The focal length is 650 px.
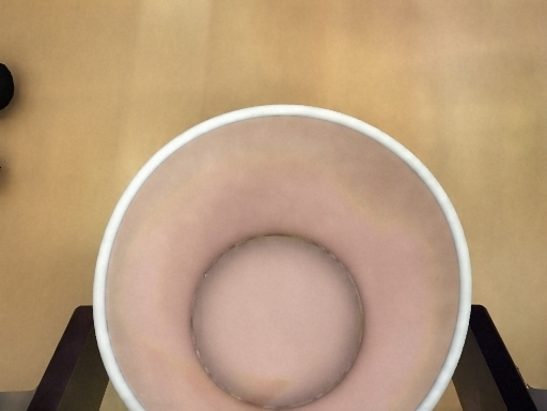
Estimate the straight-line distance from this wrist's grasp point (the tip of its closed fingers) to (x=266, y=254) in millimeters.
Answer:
49

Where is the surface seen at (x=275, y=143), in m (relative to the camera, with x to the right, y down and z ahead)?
(0.000, -0.015, 0.159)

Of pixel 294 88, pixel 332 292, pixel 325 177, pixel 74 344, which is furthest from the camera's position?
pixel 294 88

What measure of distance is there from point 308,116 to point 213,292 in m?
0.092

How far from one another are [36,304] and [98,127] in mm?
66

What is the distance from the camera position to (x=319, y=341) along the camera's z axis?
0.701 ft

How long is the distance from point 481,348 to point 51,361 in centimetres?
9.1

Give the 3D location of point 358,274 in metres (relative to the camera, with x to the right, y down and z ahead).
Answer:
(0.027, 0.022, 0.211)

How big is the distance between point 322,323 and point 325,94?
3.34 inches

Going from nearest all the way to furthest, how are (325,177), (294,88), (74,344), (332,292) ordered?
(74,344), (325,177), (332,292), (294,88)

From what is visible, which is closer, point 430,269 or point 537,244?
point 430,269

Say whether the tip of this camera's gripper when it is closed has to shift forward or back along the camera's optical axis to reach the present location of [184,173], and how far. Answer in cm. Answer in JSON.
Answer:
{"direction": "back", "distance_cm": 1.9}

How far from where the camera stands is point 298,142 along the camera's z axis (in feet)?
0.517

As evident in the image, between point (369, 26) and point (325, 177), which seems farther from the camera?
point (369, 26)

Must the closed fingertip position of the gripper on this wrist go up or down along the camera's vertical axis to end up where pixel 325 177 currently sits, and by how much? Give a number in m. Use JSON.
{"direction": "up", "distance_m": 0.034}

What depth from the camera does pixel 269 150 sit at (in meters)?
0.162

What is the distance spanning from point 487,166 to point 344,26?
0.248ft

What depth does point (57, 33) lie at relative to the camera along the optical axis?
249 mm

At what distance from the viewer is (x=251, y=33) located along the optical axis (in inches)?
9.81

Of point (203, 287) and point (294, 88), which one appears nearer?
point (203, 287)

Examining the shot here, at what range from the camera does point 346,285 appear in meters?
0.219

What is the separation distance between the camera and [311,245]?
8.74 inches

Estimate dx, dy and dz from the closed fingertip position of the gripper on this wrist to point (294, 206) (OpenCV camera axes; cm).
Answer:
(0.4, -2.7, 2.4)

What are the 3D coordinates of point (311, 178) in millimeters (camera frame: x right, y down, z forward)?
(10, -7, 176)

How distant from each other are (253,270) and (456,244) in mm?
95

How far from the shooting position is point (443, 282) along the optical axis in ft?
0.476

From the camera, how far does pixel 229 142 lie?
0.153m
